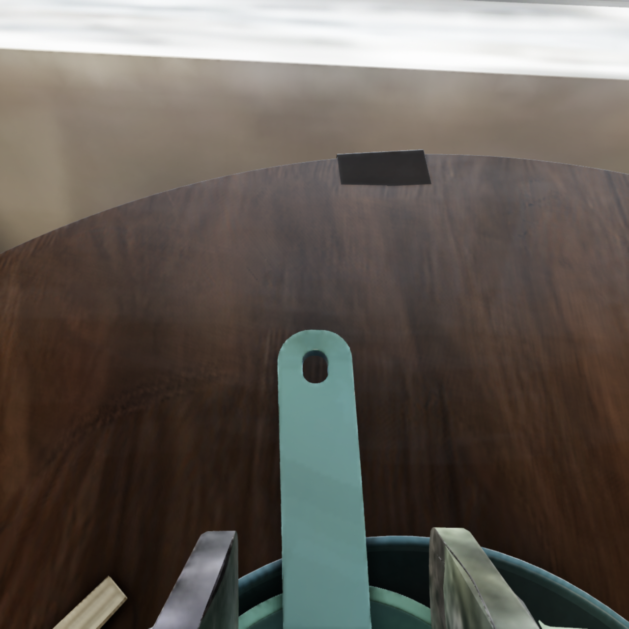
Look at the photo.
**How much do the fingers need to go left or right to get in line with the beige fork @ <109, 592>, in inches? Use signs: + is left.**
3.0

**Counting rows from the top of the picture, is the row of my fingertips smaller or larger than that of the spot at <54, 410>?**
larger

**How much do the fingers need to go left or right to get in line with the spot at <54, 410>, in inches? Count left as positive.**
4.5

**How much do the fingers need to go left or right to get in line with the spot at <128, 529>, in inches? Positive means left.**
3.0

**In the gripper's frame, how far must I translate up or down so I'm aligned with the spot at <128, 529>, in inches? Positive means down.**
1.5

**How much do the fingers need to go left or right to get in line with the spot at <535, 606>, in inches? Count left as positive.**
-2.2

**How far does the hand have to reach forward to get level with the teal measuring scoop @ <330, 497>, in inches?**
1.9

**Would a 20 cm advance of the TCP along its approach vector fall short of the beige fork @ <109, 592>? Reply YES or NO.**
NO

